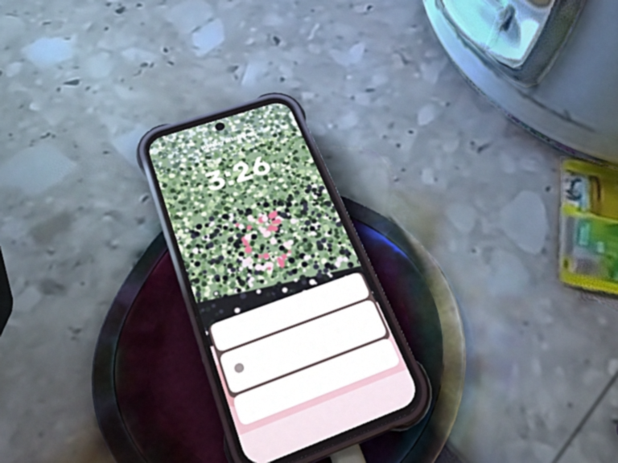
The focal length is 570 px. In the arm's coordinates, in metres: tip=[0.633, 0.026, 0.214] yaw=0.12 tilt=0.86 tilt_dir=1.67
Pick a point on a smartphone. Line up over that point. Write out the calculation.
Smartphone: pixel (275, 383)
Spot straight below the gripper: (306, 410)
Gap right in the image: about -0.013 m
Gap up in the image: about 0.011 m
Image right, in the arm's axes = (cos(yaw), sin(yaw)) = (cos(0.12), sin(0.12)) = (0.993, 0.120)
Image up, in the arm's axes = (-sin(yaw), cos(yaw)) = (-0.120, 0.993)
Move = gap right * image right + gap up * image up = -0.013 * (0.993, 0.120) + 0.011 * (-0.120, 0.993) = (-0.014, 0.009) m
New position = tip + move = (0.633, 0.026) + (-0.014, 0.009) = (0.619, 0.035) m
Distance to move = sqrt((-0.014)^2 + 0.009^2) = 0.017 m
Already lined up (within 0.02 m)? 0.017 < 0.02, so yes
